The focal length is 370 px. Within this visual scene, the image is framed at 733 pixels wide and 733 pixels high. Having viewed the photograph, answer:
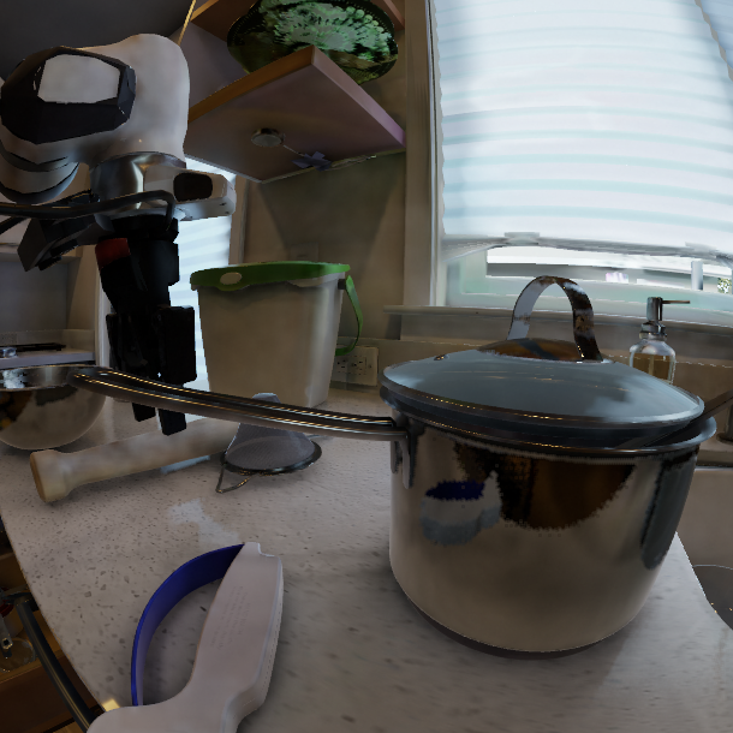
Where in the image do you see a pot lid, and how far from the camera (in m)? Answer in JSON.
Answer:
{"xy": [538, 380], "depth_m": 0.127}

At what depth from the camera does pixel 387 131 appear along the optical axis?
585 millimetres

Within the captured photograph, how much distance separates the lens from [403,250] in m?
0.680

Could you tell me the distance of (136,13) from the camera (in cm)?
87.9

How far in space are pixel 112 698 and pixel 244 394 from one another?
1.615ft

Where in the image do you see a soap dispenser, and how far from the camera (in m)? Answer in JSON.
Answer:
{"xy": [657, 352], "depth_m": 0.358}

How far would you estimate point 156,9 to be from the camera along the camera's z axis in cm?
89.2

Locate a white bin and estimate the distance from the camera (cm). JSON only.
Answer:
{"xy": [257, 321], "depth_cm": 51.5}

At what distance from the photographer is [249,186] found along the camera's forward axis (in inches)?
33.94

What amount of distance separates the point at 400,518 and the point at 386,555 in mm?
66

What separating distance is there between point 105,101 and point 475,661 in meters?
0.388

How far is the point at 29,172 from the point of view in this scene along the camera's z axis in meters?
0.181

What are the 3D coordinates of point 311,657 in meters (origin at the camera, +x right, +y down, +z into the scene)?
(-0.023, 0.123, 0.123)

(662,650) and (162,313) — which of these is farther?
(162,313)

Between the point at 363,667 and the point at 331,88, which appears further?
the point at 331,88

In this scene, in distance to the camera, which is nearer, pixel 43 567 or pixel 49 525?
pixel 43 567

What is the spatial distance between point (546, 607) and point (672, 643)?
8.9 cm

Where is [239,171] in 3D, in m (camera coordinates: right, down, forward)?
(-0.298, -0.457, 0.758)

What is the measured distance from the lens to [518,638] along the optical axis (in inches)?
4.42

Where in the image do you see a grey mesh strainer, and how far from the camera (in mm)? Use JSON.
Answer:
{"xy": [257, 457], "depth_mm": 301}

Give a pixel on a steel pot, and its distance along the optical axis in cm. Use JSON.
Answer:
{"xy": [496, 513], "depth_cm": 11.3}

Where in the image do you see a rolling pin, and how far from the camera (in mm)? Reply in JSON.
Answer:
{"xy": [53, 472], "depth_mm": 199}

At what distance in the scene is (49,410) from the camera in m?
0.268
